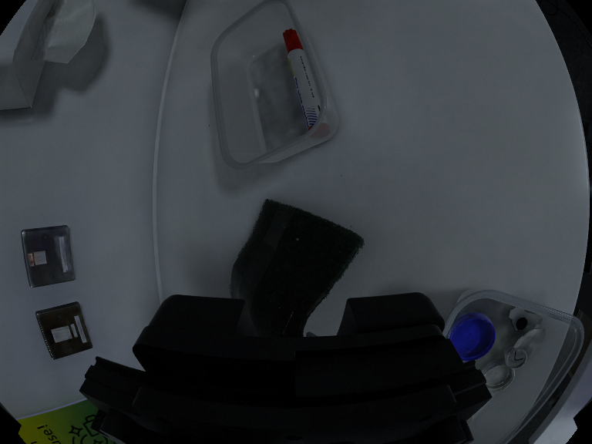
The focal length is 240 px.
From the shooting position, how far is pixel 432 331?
0.118 feet

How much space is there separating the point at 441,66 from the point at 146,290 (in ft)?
1.713

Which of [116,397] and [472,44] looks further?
[472,44]

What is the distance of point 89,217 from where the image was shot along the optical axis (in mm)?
279

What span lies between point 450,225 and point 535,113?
123 millimetres

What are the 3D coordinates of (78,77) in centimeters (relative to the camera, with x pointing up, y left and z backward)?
(23.1, 34.8, -22.1)

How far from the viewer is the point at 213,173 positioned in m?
0.291

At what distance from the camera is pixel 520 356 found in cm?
11.0

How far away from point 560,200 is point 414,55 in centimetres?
17.1

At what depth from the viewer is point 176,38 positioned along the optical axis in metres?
0.358

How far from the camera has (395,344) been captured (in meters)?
0.035

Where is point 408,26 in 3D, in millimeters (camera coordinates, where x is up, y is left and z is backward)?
(180, -104, -153)

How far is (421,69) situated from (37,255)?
1.661 ft

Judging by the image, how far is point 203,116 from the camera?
301 millimetres

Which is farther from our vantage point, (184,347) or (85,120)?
(85,120)

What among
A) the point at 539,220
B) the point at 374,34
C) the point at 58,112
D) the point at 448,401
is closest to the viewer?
the point at 448,401

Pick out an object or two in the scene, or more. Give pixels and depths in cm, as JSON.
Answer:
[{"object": "dark green cloth", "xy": [293, 247], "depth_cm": 17.4}, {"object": "clear container", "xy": [261, 90], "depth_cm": 24.1}]

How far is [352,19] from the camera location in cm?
18.0
